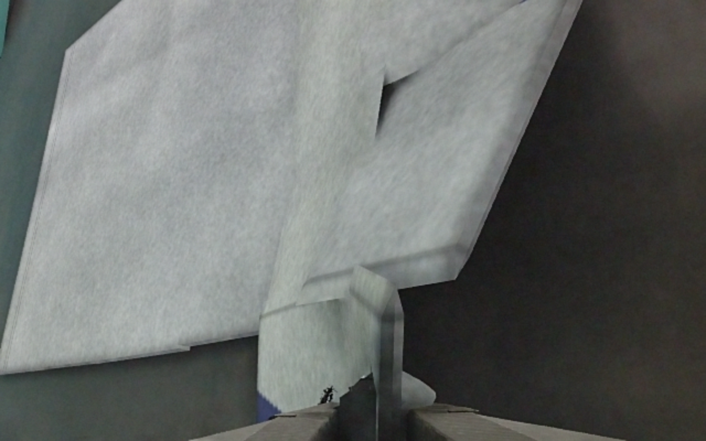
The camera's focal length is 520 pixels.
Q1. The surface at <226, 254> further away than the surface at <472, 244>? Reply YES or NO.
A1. YES

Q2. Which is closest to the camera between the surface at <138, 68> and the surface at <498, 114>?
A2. The surface at <498, 114>

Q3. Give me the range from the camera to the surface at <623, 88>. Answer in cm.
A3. 15 cm

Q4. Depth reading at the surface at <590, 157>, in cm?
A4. 15 cm

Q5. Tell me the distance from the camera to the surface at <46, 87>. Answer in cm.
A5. 49 cm

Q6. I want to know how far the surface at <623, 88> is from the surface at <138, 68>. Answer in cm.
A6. 31 cm

